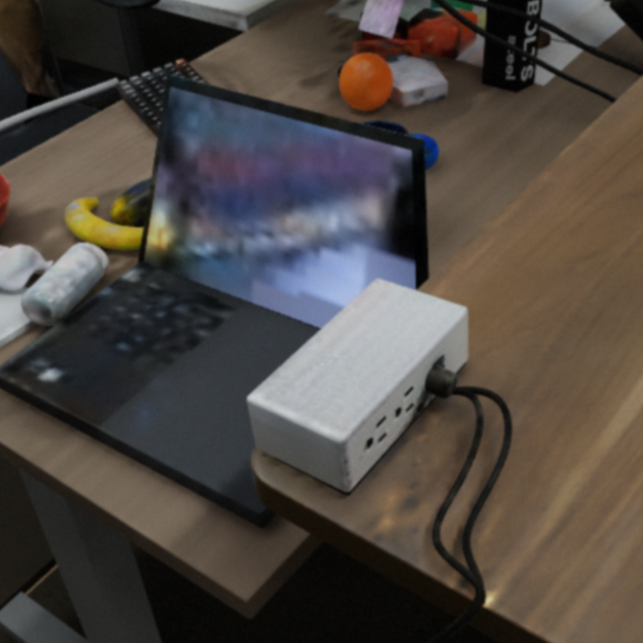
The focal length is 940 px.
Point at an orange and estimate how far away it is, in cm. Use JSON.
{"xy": [366, 69], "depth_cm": 124.2}
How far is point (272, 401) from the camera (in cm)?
53.7
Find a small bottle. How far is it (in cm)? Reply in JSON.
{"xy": [46, 309], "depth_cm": 94.7}
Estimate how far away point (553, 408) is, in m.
0.573
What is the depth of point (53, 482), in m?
0.823
